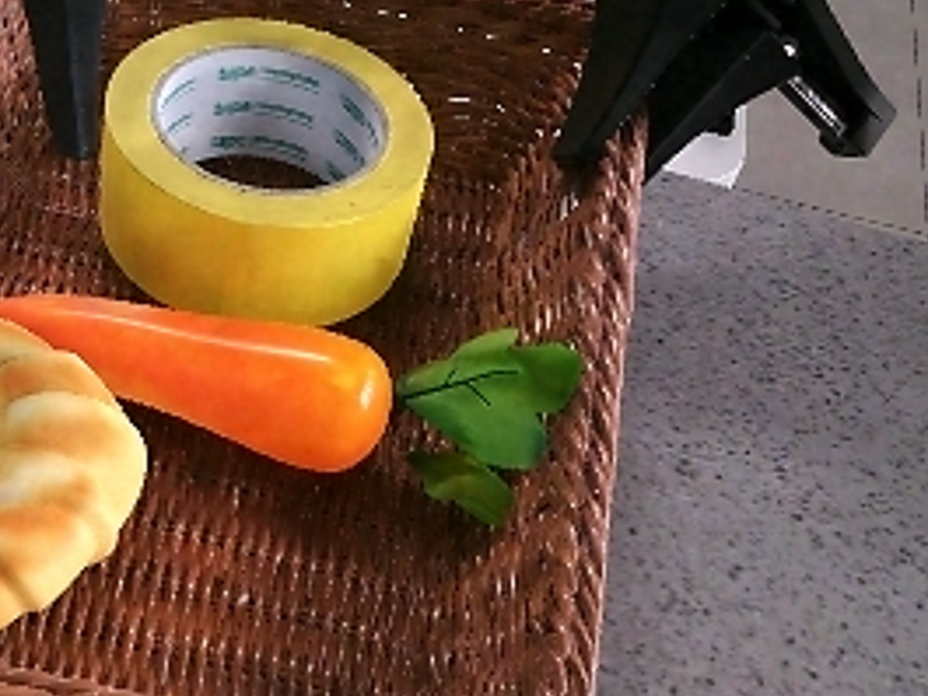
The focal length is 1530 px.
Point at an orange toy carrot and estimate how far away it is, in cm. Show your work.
Pixel: (492, 386)
Opposite edges: (62, 293), (545, 440)
Apparent size = √((545 - 62)² + (440 - 293)²) = 505 px
Actual size ≈ 15.5 cm
Depth = focal length · actual size / apparent size = 1530 · 15.5 / 505 = 47.0 cm
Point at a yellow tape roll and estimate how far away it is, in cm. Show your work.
Pixel: (229, 103)
Opposite edges: (101, 152), (423, 189)
Apparent size = √((423 - 101)² + (189 - 152)²) = 324 px
Actual size ≈ 10.5 cm
Depth = focal length · actual size / apparent size = 1530 · 10.5 / 324 = 49.6 cm
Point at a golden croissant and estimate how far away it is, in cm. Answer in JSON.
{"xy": [43, 515], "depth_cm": 41.3}
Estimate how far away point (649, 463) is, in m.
0.52
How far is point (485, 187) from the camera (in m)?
0.57
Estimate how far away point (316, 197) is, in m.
0.48
